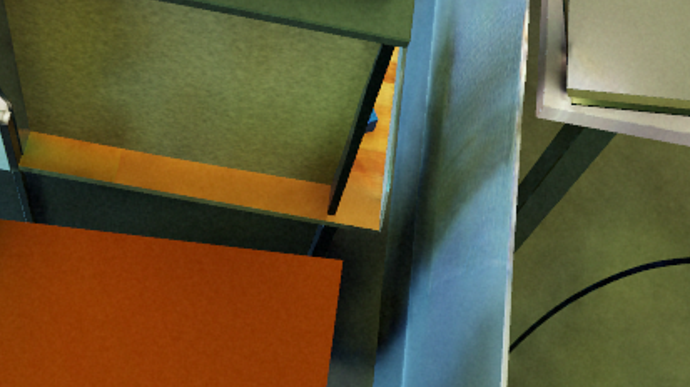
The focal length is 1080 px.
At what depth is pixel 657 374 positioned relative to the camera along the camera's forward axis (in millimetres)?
1729

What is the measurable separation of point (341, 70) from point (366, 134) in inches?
9.96

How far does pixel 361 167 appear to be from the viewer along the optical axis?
1.185 meters

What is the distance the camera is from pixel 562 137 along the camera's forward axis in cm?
125.9

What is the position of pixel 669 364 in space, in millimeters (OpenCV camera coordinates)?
(517, 273, 1739)

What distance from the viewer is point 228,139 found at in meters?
1.098

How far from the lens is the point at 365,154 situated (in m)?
1.193

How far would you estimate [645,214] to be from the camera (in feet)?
6.056

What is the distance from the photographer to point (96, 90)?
3.411 ft

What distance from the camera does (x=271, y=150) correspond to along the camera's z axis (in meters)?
1.111

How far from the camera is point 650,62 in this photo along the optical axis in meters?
1.086

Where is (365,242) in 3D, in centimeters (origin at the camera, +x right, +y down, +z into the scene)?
(3.2, 7.9, 173.9)

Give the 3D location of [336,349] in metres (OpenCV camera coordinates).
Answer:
(-0.013, 0.240, 1.658)
